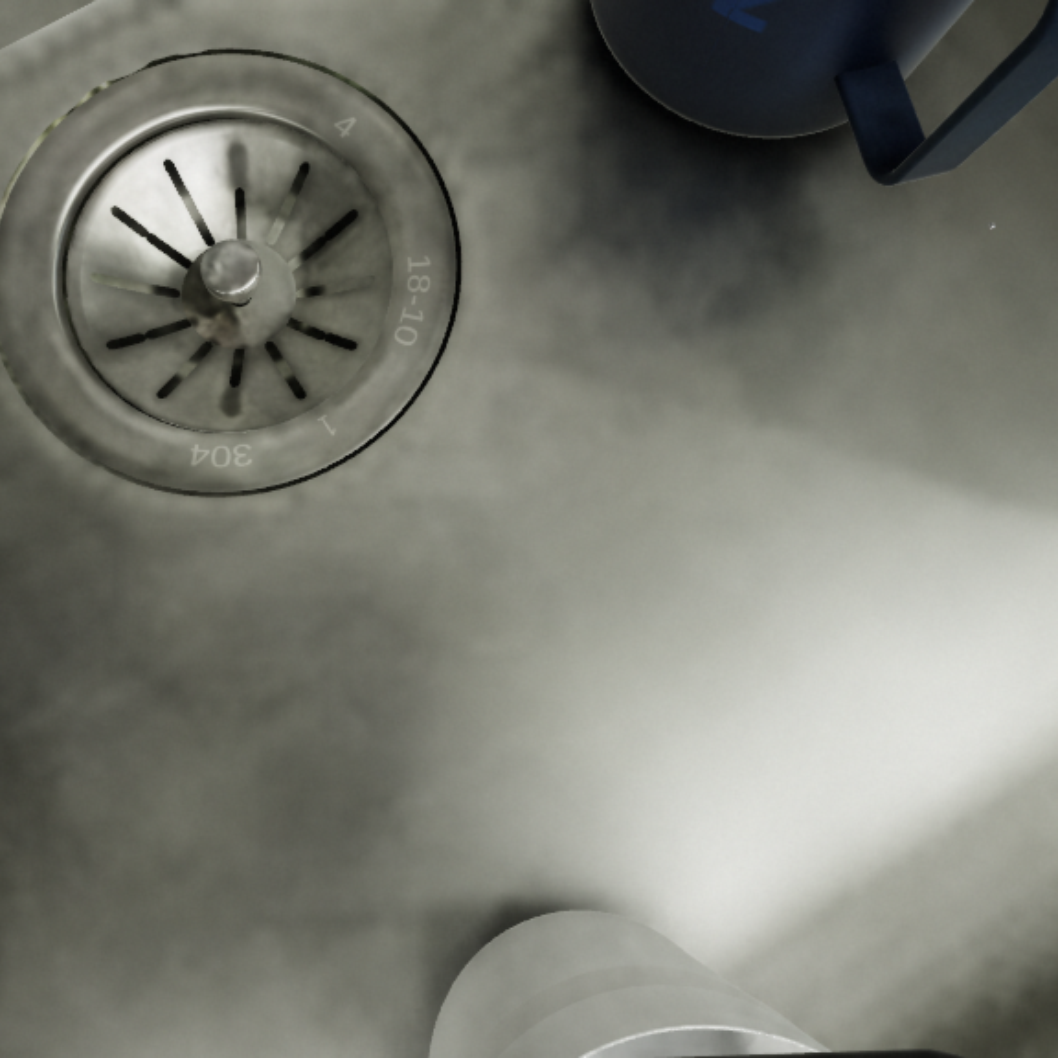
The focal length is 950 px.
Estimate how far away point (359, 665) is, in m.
0.219
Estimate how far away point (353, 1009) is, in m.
0.206
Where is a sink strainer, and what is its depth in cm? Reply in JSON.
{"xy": [303, 243], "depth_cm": 25.4}
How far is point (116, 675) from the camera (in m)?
0.218
